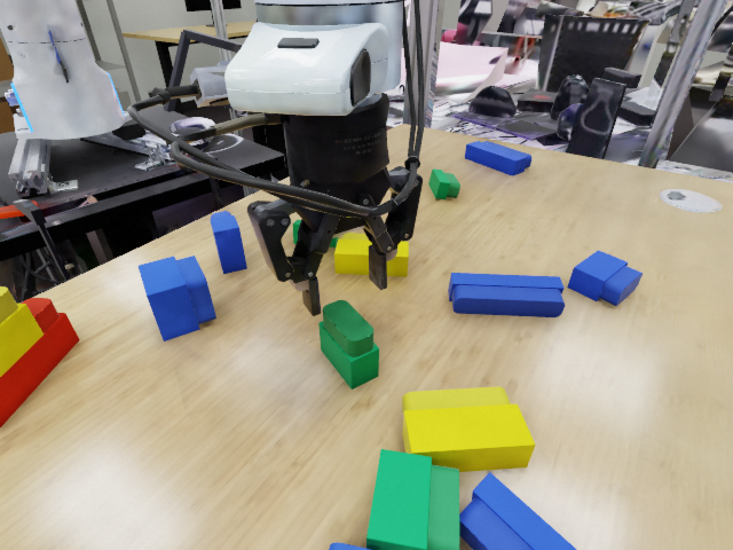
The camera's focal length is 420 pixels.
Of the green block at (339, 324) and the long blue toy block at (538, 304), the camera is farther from the long blue toy block.
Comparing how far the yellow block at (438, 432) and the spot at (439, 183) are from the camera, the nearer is the yellow block at (438, 432).
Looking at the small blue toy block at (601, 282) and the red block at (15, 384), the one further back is the small blue toy block.
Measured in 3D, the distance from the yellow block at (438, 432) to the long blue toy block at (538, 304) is 22.0 cm.
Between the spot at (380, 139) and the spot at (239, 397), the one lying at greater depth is the spot at (239, 397).
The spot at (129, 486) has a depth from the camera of 32.6 cm.
